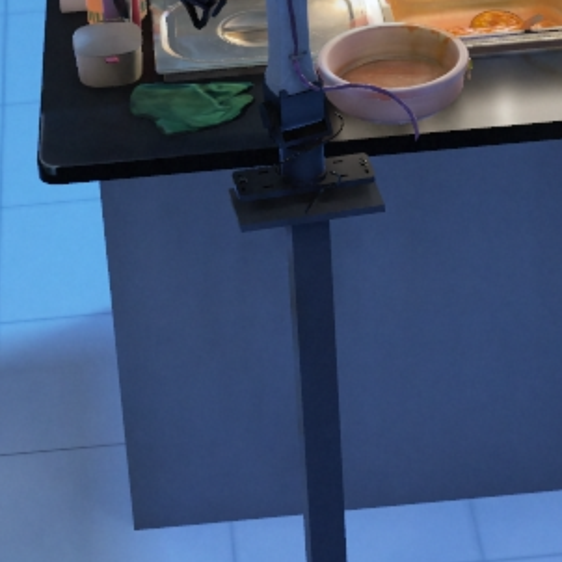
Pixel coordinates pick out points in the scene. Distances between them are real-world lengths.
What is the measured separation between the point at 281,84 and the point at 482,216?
617 millimetres

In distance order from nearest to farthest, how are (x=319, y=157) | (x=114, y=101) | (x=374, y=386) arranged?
(x=319, y=157)
(x=114, y=101)
(x=374, y=386)

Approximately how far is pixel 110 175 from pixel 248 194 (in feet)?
0.903

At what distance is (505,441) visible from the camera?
4699 millimetres

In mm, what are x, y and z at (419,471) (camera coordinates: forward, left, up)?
(4718, -231, -318)

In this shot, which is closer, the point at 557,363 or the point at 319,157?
the point at 319,157

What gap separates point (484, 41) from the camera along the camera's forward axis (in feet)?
14.433

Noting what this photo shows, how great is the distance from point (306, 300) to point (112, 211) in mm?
421

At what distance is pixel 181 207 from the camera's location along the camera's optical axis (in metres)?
4.393

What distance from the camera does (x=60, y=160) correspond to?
419.1cm

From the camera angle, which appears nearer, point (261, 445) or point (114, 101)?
point (114, 101)

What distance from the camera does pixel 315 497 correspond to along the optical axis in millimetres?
4323

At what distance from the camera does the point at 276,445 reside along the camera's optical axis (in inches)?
183.54

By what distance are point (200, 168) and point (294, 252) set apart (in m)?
0.226

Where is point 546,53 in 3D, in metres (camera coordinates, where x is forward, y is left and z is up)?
(4.387, -0.412, 0.354)

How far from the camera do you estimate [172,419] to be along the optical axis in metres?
4.614

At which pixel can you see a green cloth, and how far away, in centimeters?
(194, 103), 430.1 centimeters

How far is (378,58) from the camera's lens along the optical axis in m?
4.352
